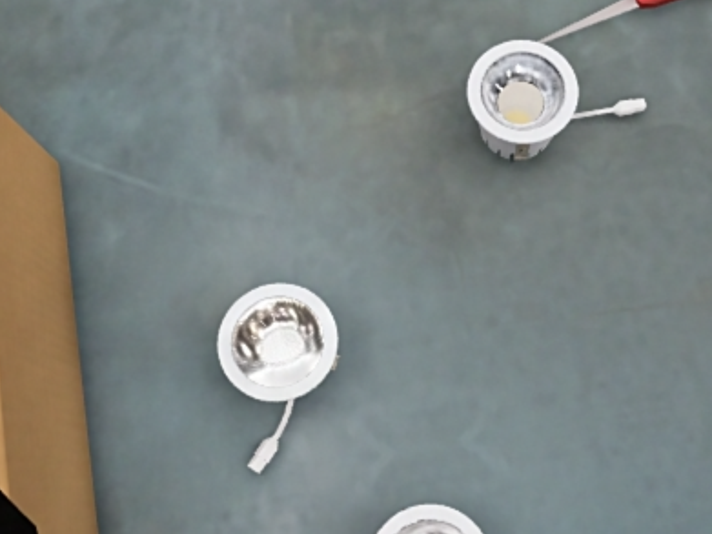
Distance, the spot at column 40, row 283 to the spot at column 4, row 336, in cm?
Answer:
7.7 cm
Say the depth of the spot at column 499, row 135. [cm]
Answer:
53.5 cm
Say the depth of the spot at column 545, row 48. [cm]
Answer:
54.6 cm
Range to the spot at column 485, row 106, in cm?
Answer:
54.4 cm
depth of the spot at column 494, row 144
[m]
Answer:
0.570 m
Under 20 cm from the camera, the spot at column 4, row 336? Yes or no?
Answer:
No
